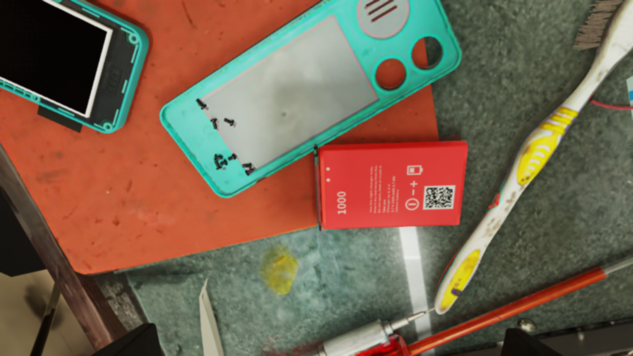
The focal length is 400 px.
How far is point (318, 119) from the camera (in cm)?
17.6
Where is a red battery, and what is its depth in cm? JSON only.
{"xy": [406, 173], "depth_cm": 18.1}
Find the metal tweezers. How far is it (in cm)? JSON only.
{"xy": [209, 333], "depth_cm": 22.2}
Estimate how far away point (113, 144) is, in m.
0.187
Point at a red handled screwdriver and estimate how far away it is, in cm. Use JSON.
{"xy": [467, 326], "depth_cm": 21.6}
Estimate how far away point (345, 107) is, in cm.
17.4
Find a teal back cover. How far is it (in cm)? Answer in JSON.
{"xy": [312, 98], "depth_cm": 17.3}
